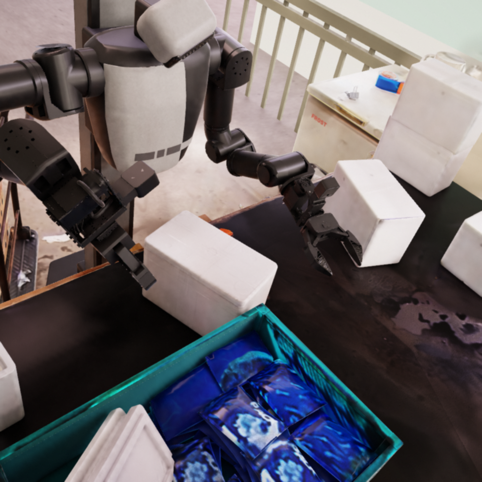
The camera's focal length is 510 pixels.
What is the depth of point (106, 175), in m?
1.544
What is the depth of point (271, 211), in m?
1.647
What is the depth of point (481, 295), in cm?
151.6
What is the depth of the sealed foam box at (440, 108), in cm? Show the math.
Physical size ≈ 25.1 cm
Edge pixels: (426, 138), (460, 71)
Size in the image = √((460 - 426)² + (138 - 71)²) = 75 px
Depth = focal length · physical size / size in the image = 510 · 25.1 / 75 = 170.7 cm
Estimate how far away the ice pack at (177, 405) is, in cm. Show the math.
Physical size ≈ 13.9 cm
Edge pixels: (156, 419), (217, 382)
Size in the image = √((217 - 156)² + (419 - 382)²) = 71 px
Depth = focal length · physical size / size in the image = 510 · 13.9 / 71 = 99.8 cm
